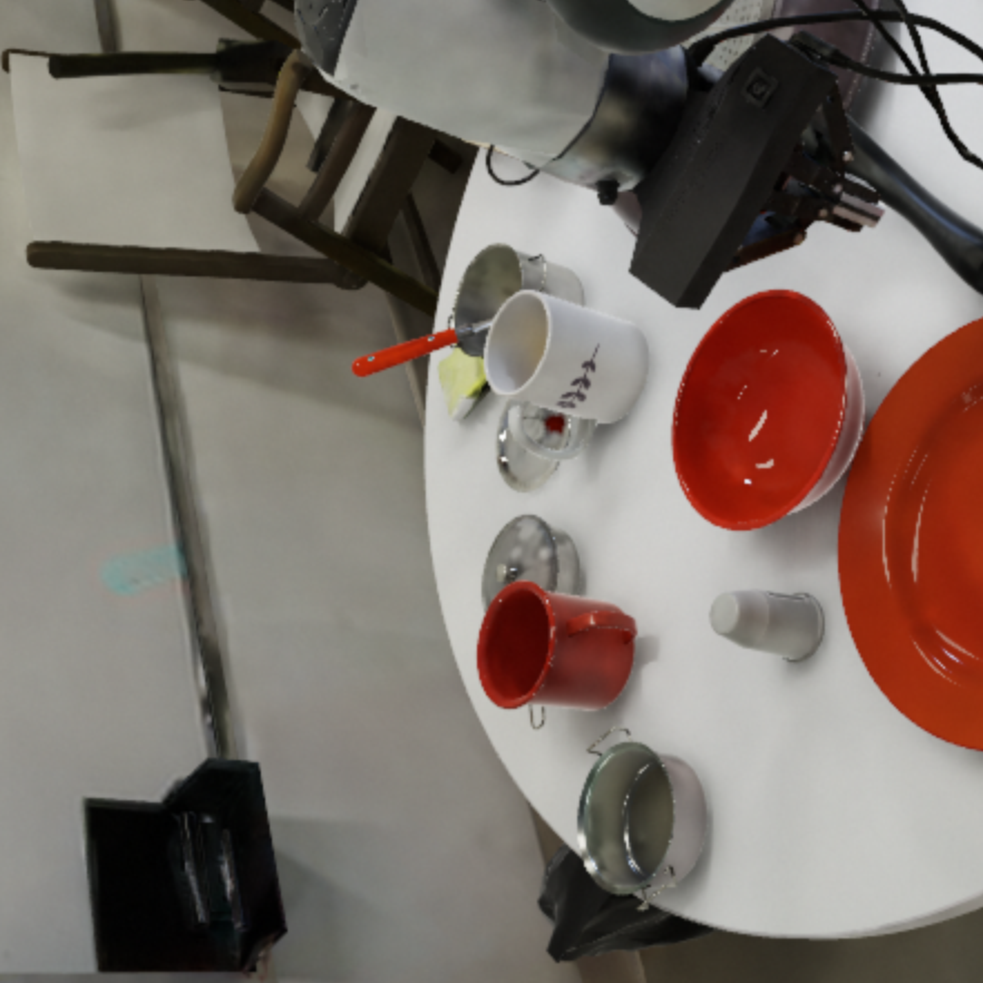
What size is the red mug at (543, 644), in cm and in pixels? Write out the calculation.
Real span ≈ 11.6 cm
Edge pixels: (477, 643), (635, 647)
Span in the image = sqrt((635 - 477)^2 + (647 - 643)^2) = 158 px
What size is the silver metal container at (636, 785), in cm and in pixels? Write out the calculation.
Real span ≈ 10.0 cm
Edge pixels: (599, 884), (669, 753)
Span in the image = sqrt((669 - 599)^2 + (884 - 753)^2) = 149 px
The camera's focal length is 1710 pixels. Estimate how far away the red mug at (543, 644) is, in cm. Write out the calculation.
Distance = focal length * real span / span in the image = 1710 * 11.6 / 158 = 125.5 cm
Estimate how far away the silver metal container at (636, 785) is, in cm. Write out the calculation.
Distance = focal length * real span / span in the image = 1710 * 10.0 / 149 = 114.8 cm
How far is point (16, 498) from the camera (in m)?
2.071
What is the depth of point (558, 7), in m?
0.681
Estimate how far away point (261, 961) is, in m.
1.852
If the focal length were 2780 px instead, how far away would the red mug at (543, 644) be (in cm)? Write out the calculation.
Distance = focal length * real span / span in the image = 2780 * 11.6 / 158 = 204.1 cm
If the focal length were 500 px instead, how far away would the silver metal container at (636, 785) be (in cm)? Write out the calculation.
Distance = focal length * real span / span in the image = 500 * 10.0 / 149 = 33.6 cm
